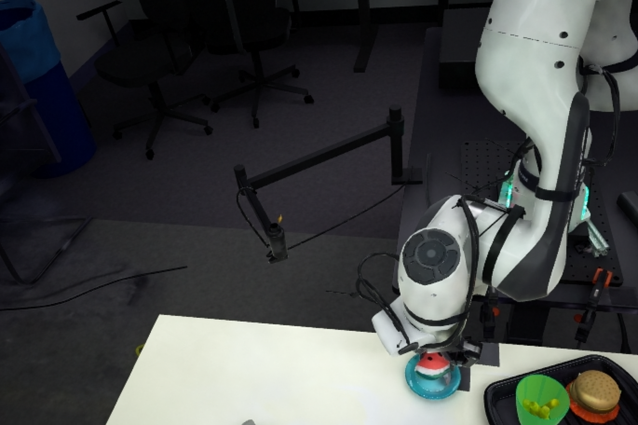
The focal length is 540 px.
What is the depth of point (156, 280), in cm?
236.0
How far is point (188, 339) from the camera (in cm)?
112.3
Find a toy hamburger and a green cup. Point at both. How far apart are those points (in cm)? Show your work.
Toy hamburger: at (591, 400), depth ≈ 84.6 cm
Green cup: at (547, 389), depth ≈ 87.6 cm
Difference in the image plane ≈ 5.7 cm
Depth difference = 87.6 - 84.6 = 3.0 cm
Straight-line distance = √(difference in the image plane² + depth difference²) = √(5.7² + 3.0²) = 6.4 cm
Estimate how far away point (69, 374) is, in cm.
206.1
